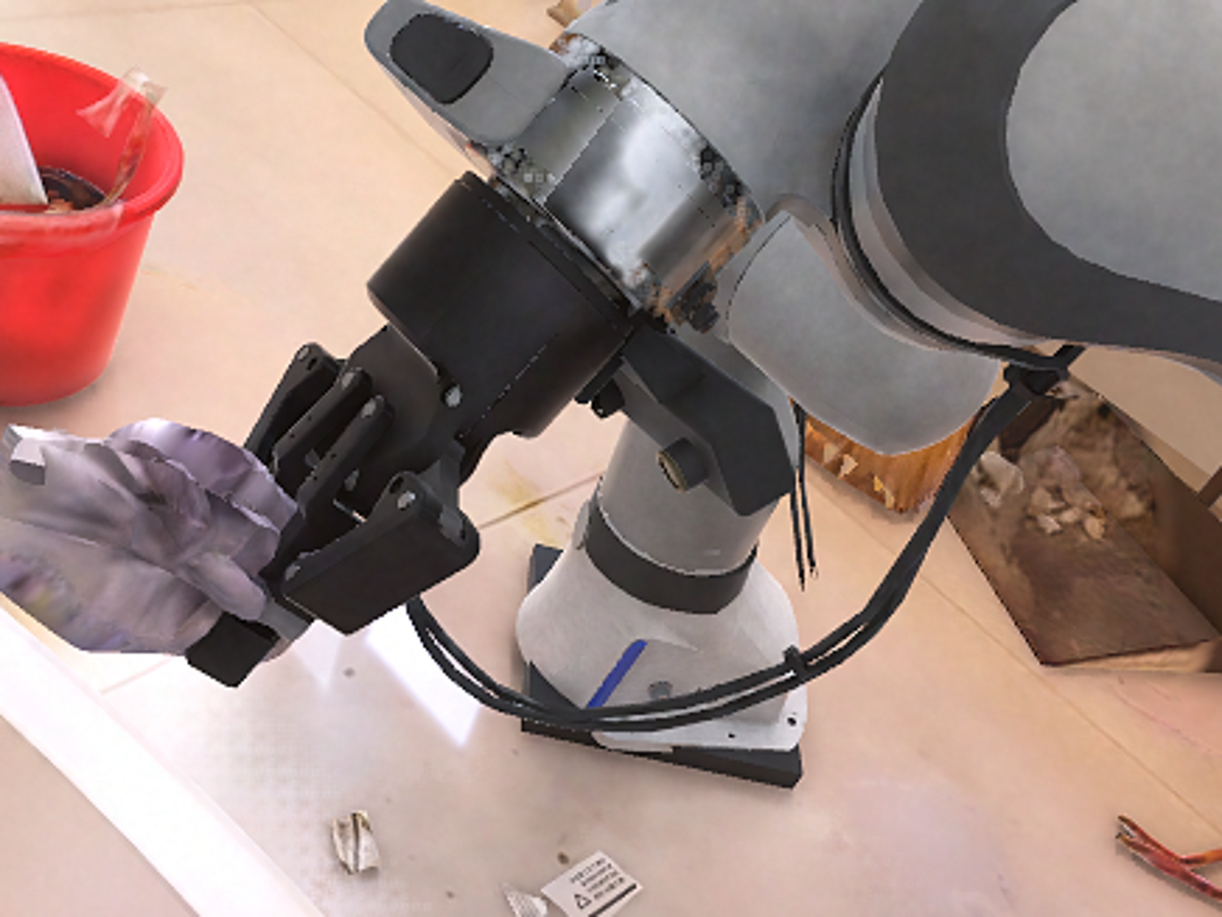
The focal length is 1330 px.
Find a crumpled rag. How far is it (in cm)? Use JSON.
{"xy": [110, 562], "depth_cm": 40.8}
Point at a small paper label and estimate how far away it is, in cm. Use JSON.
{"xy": [587, 884], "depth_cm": 84.0}
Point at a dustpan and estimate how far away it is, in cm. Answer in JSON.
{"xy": [1119, 567], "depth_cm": 126.7}
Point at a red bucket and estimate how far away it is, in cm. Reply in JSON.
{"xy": [7, 335], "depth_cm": 92.9}
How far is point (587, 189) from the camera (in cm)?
38.5
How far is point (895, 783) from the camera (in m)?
0.986
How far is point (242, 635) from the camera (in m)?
0.433
